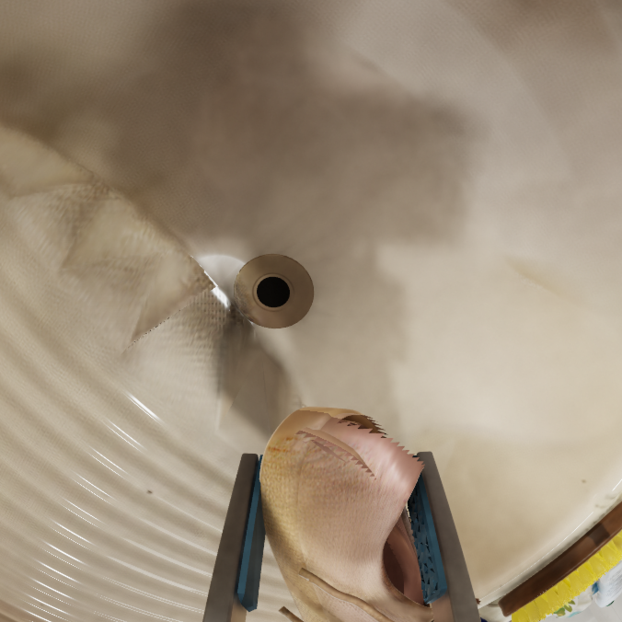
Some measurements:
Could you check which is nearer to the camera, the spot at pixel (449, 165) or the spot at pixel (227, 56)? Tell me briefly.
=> That would be the spot at pixel (227, 56).
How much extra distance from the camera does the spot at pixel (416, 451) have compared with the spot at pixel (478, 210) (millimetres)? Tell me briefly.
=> Around 59 mm, I think.
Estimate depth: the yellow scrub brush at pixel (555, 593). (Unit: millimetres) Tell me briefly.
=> Approximately 108 mm.
